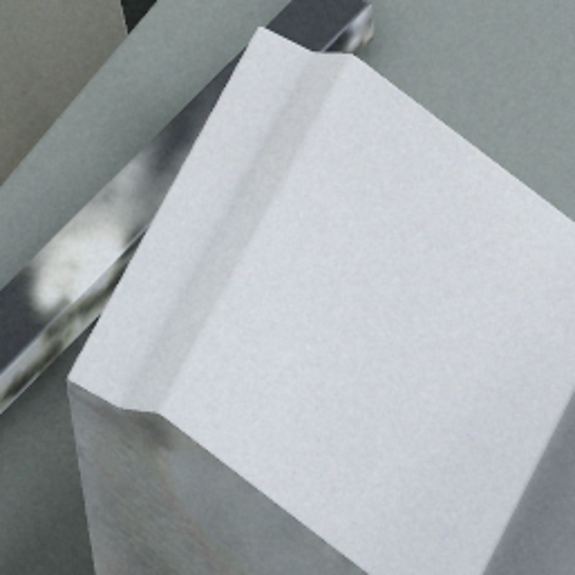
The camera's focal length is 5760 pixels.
Could you tell me how far apart the white carton at (354, 280) and point (502, 233) really are? Answer: About 0.05m
How far do you reckon point (573, 562) is from point (430, 66)? Answer: About 0.25m
Tell me the distance from the viewpoint to the white carton at (354, 280). Answer: About 1.92m
Depth-wise, which is further back, point (573, 562) or point (25, 32)? Answer: Point (25, 32)
Estimate the distance from the camera to point (430, 66). Answer: About 2.20m
